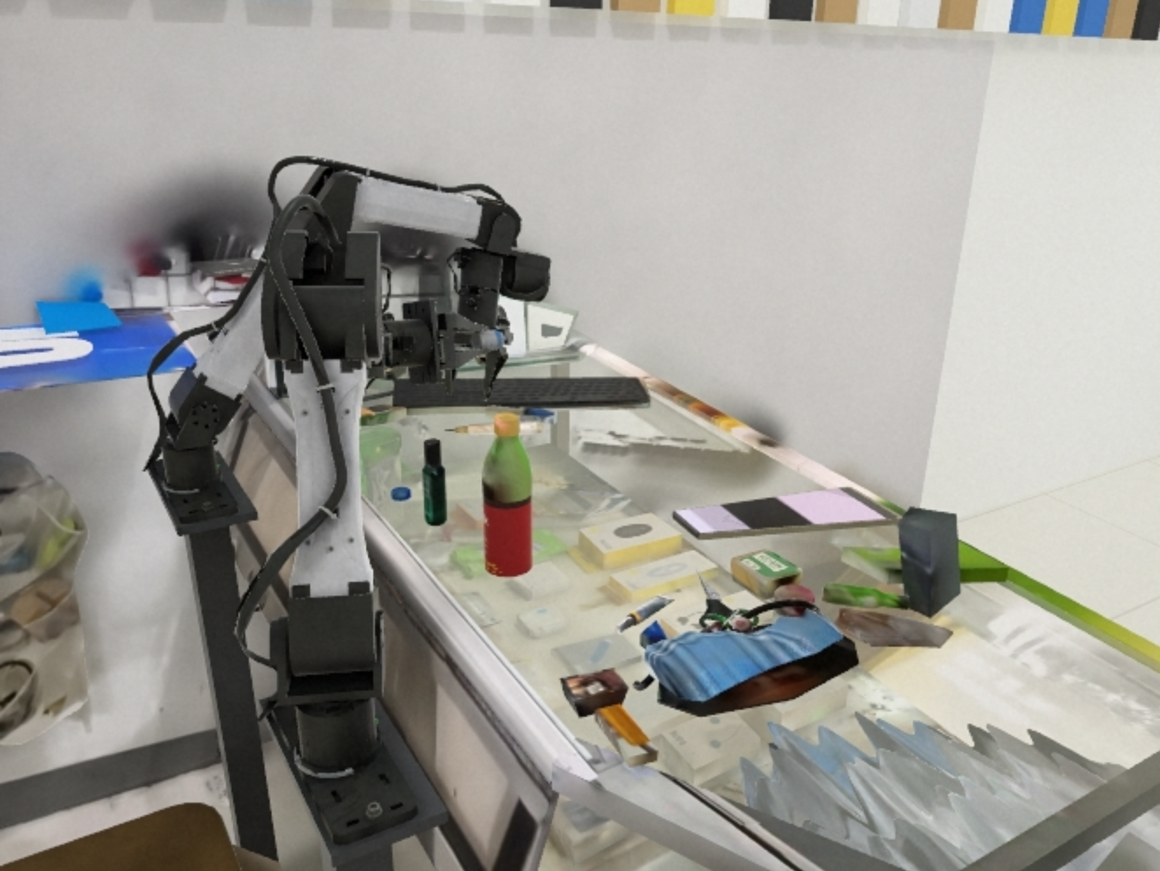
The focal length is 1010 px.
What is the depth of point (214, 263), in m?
1.673
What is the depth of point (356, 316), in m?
0.830
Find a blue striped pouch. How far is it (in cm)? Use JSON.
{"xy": [733, 658], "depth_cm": 97.3}
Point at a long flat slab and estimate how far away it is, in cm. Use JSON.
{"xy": [833, 509], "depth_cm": 136.4}
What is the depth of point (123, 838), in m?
1.216
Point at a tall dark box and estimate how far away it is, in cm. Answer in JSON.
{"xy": [927, 586], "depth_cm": 113.1}
